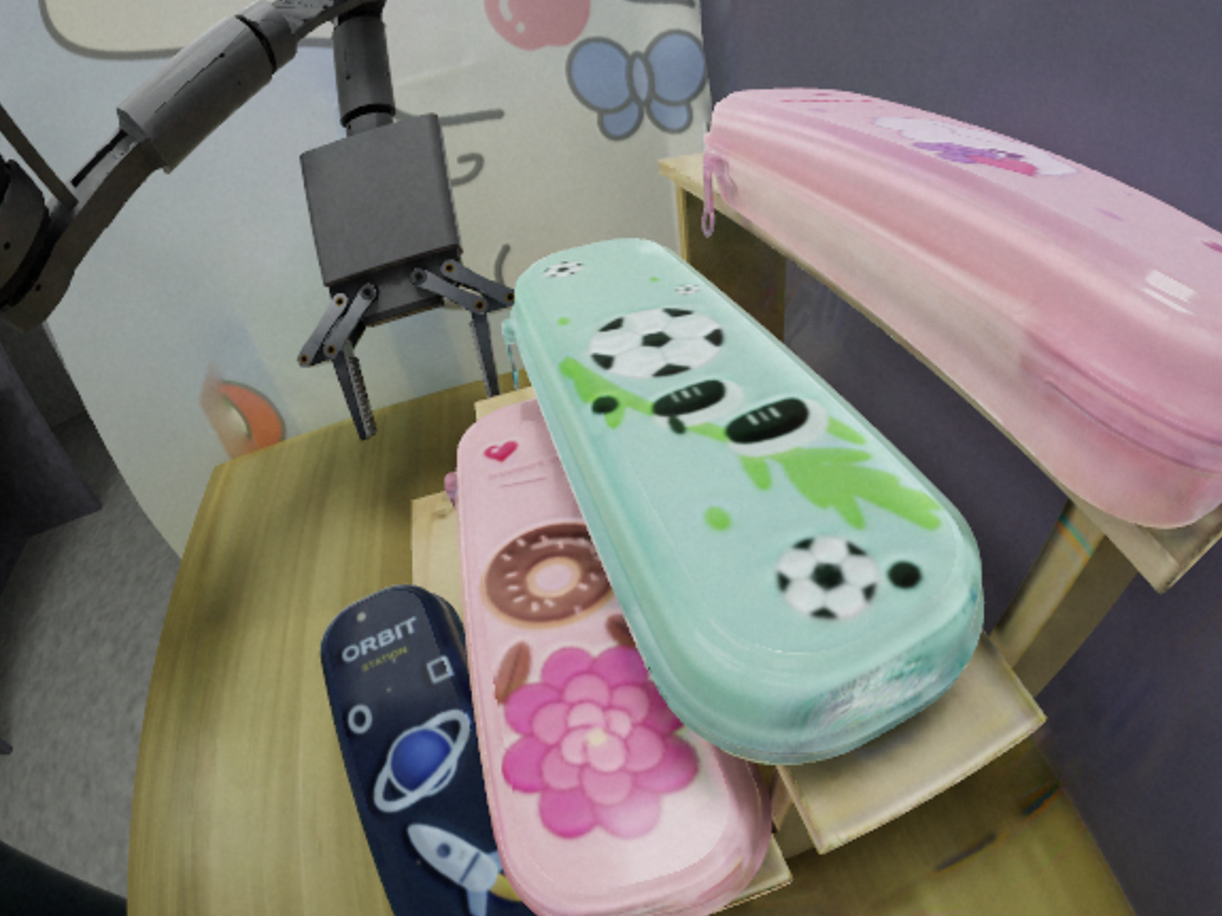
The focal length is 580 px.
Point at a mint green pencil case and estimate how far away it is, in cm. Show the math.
Pixel: (655, 398)
Endpoints: (597, 550), (870, 423)
Size in the image = √((870 - 597)² + (550 - 423)²) = 301 px
Actual size ≈ 7.1 cm
Distance = focal length · actual size / size in the image = 580 · 7.1 / 301 = 13.7 cm
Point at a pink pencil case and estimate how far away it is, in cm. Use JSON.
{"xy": [1165, 358], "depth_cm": 6.0}
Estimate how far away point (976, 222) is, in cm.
9.0
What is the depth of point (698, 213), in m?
0.278
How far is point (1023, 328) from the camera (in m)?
0.082
